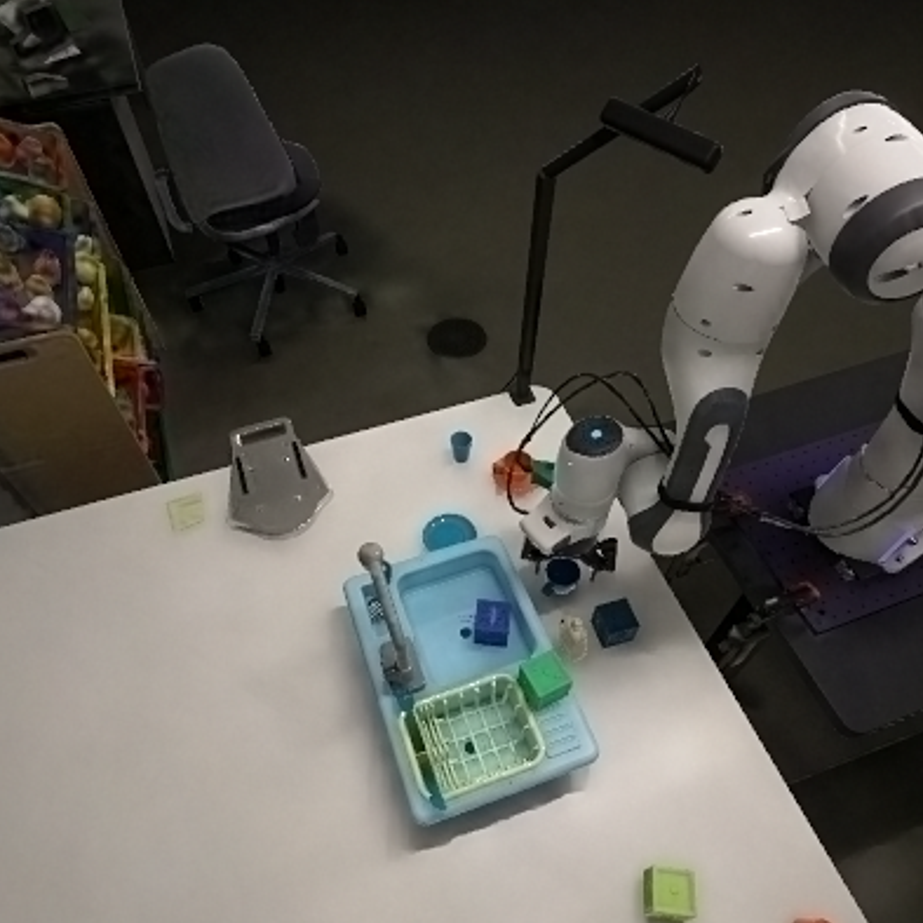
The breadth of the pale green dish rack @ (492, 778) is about 7.1 in.
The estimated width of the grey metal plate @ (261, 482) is 7.0 in.
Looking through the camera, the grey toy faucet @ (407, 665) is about 37.0 in away.
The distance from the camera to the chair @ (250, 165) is 83.1 in.
